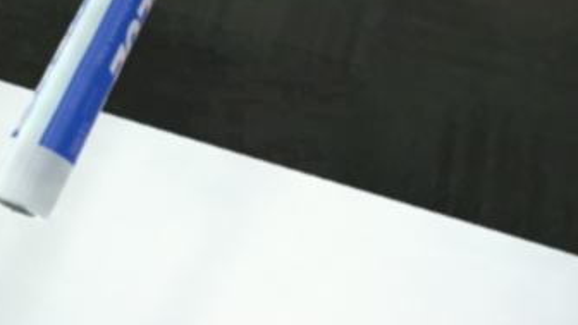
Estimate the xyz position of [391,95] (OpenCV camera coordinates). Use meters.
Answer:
(0.137, -0.090, 1.316)

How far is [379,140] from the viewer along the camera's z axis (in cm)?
126.6

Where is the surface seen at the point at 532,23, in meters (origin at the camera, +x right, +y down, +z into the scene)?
(0.356, -0.204, 1.432)

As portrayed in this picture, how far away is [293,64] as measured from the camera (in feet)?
4.376

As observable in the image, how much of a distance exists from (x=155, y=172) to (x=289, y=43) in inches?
37.51

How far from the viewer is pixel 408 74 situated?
4.406 feet

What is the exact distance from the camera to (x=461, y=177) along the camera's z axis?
1241mm

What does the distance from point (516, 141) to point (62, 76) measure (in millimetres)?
1088

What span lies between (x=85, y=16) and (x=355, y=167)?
3.214ft

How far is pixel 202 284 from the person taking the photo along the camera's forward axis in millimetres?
390

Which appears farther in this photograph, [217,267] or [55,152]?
[217,267]

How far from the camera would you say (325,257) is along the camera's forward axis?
403mm

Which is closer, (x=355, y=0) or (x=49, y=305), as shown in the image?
(x=49, y=305)

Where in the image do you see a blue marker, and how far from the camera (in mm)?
(31,190), 251 mm

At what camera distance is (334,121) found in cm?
127.9

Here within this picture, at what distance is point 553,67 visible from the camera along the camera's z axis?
137.9 centimetres

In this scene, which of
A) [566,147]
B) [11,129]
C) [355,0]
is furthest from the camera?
[355,0]

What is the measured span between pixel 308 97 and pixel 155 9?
0.842 ft
